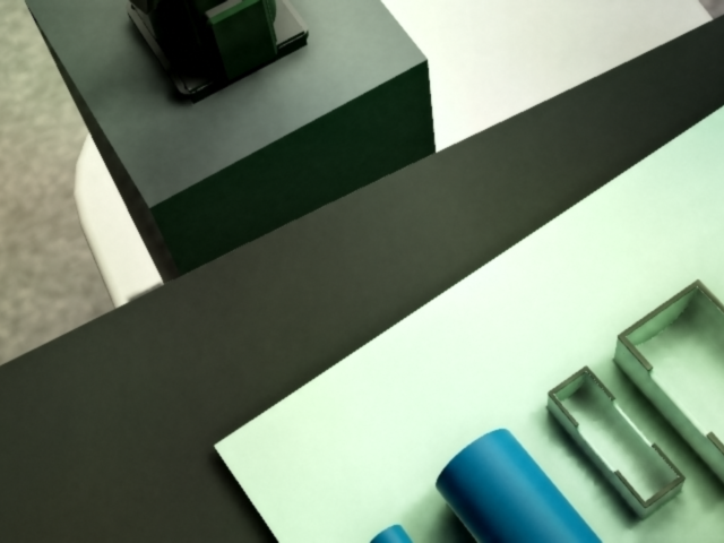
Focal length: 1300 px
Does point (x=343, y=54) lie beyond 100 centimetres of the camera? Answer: No
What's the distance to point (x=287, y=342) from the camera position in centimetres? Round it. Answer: 52 centimetres
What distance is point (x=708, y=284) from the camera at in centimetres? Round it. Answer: 50 centimetres
